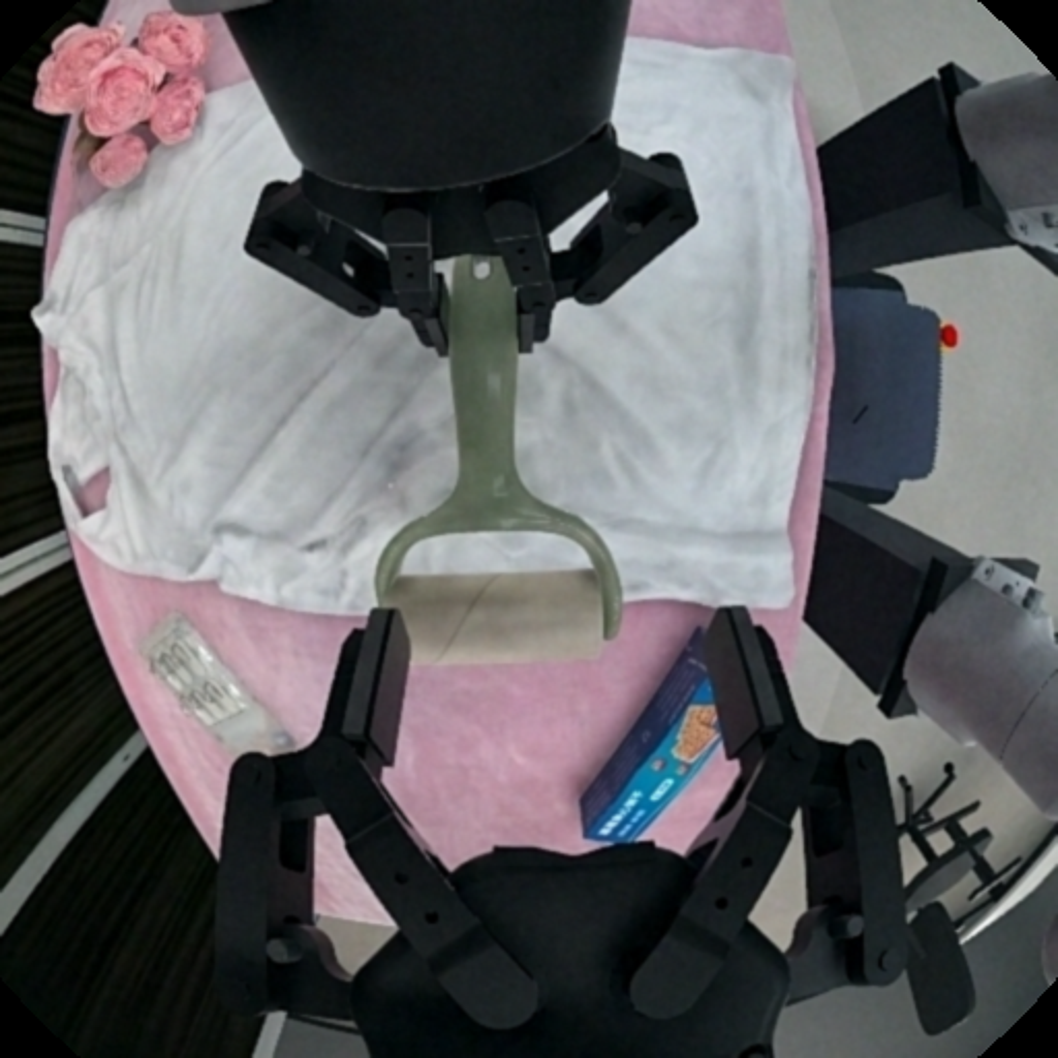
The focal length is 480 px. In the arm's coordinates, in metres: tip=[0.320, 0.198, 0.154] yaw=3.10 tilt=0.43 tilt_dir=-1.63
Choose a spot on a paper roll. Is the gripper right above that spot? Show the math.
Paper roll: at (505, 633)
Going straight down, the gripper lands at: (548, 530)
Gap right in the image: about -0.019 m
Gap up in the image: about -0.045 m
Image right, in the arm's axes = (cos(yaw), sin(yaw)) = (cos(3.10), sin(3.10)) = (-0.999, 0.042)
Image up, in the arm's axes = (-sin(yaw), cos(yaw)) = (-0.042, -0.999)
Move = gap right * image right + gap up * image up = -0.019 * (-0.999, 0.042) + (-0.045) * (-0.042, -0.999) = (0.021, 0.044) m
Goal = tip + move = (0.320, 0.198) + (0.021, 0.044) = (0.341, 0.242) m
Distance to move = sqrt(0.021^2 + 0.044^2) = 0.049 m
Lined up (within 0.02 m)? 0.049 >= 0.02, so no
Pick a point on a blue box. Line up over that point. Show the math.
Blue box: at (691, 722)
Going straight down, the gripper lands at: (548, 530)
Gap right in the image: about 0.111 m
Gap up in the image: about -0.171 m
Image right, in the arm's axes = (cos(yaw), sin(yaw)) = (cos(3.10), sin(3.10)) = (-0.999, 0.042)
Image up, in the arm's axes = (-sin(yaw), cos(yaw)) = (-0.042, -0.999)
Move = gap right * image right + gap up * image up = 0.111 * (-0.999, 0.042) + (-0.171) * (-0.042, -0.999) = (-0.104, 0.175) m
Goal = tip + move = (0.320, 0.198) + (-0.104, 0.175) = (0.216, 0.373) m
Distance to move = sqrt((-0.104)^2 + 0.175^2) = 0.204 m
Already lined up (within 0.02 m)? 0.204 >= 0.02, so no
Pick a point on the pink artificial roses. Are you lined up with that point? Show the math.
Pink artificial roses: at (180, 118)
Going straight down, the gripper lands at: (548, 530)
Gap right in the image: about -0.275 m
Gap up in the image: about 0.298 m
Image right, in the arm's axes = (cos(yaw), sin(yaw)) = (cos(3.10), sin(3.10)) = (-0.999, 0.042)
Image up, in the arm's axes = (-sin(yaw), cos(yaw)) = (-0.042, -0.999)
Move = gap right * image right + gap up * image up = -0.275 * (-0.999, 0.042) + 0.298 * (-0.042, -0.999) = (0.262, -0.309) m
Goal = tip + move = (0.320, 0.198) + (0.262, -0.309) = (0.582, -0.111) m
Distance to move = sqrt(0.262^2 + (-0.309)^2) = 0.405 m
Lined up (within 0.02 m)? 0.405 >= 0.02, so no
